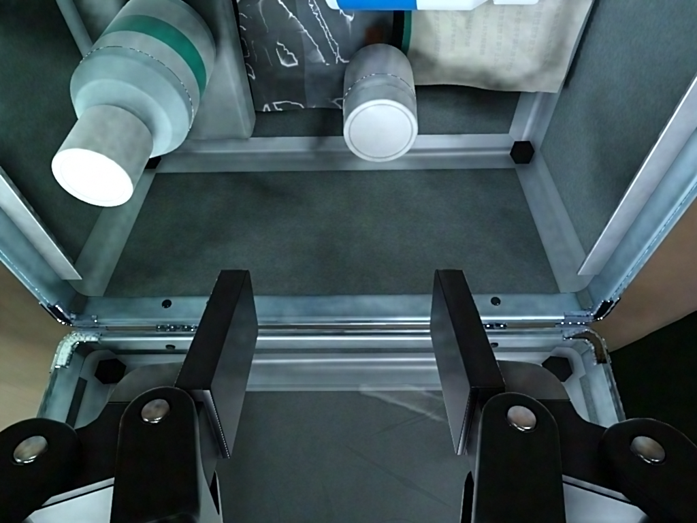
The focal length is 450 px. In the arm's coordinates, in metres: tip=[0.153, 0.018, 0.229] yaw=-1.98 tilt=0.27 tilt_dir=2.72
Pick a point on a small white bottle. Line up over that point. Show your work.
Small white bottle: pixel (373, 92)
Going straight down, the gripper lands at: (346, 41)
Error right in the image ≈ 0.012 m
Error up in the image ≈ -0.002 m
Image right, in the arm's axes = (cos(yaw), sin(yaw)) = (cos(-1.98), sin(-1.98)) = (-0.398, -0.917)
Image up, in the arm's axes = (-sin(yaw), cos(yaw)) = (0.917, -0.398)
Move = error right · image right + error up · image up = 0.012 · (-0.398, -0.917) + (-0.002) · (0.917, -0.398) = (-0.007, -0.010) m
Target = tip + move = (0.153, 0.018) + (-0.007, -0.010) = (0.146, 0.008) m
Length of the move = √((-0.007)² + (-0.010)²) = 0.012 m
Lined up before the move (within 0.02 m)? 0.012 < 0.02, so yes
